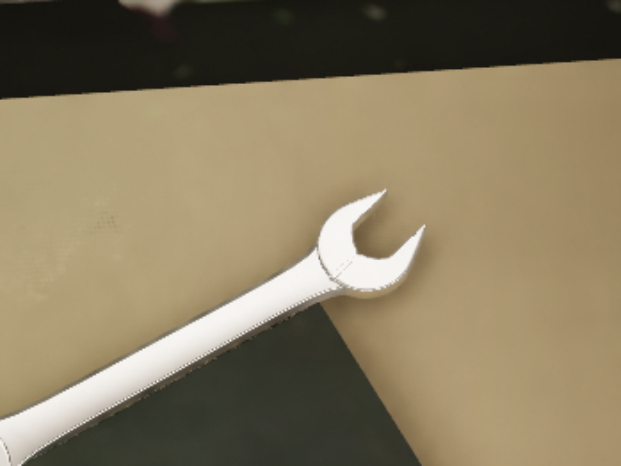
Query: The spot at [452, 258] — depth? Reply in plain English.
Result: It's about 106.0 cm away.
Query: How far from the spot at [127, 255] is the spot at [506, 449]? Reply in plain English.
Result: I'd say 12.5 cm.
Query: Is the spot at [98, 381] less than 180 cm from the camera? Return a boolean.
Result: True
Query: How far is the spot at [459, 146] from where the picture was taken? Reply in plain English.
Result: Approximately 107.2 cm.
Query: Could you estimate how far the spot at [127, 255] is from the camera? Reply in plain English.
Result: It's 105.6 cm away.
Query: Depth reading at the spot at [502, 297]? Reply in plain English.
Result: The camera is 105.6 cm from the spot at [502, 297].
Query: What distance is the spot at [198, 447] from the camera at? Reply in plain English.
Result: About 101.1 cm.
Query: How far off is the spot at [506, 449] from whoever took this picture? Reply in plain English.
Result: Estimated at 104.0 cm.
